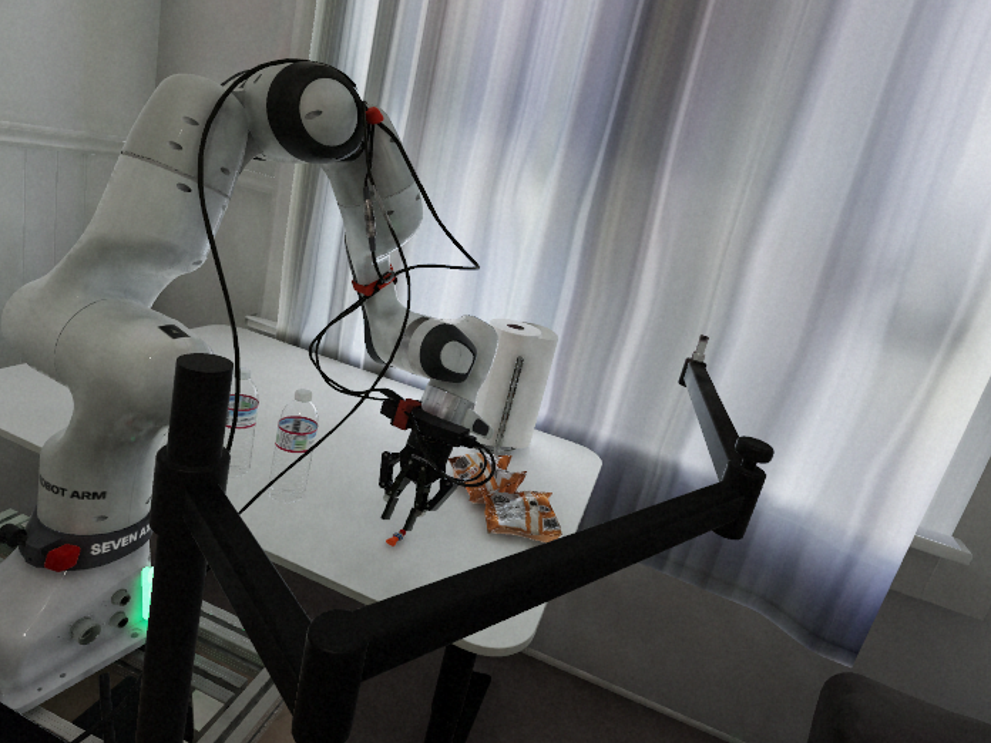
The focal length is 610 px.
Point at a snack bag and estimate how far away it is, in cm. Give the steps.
Pixel: (530, 517)
Edge pixels: (484, 512), (556, 517)
Apparent size = √((556 − 484)² + (517 − 512)²) = 72 px
Physical size ≈ 13.3 cm
Depth = focal length × physical size ÷ apparent size = 610 × 13.3 ÷ 72 = 112.7 cm
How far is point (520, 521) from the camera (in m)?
1.104
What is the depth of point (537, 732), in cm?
160.3
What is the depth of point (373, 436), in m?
1.351
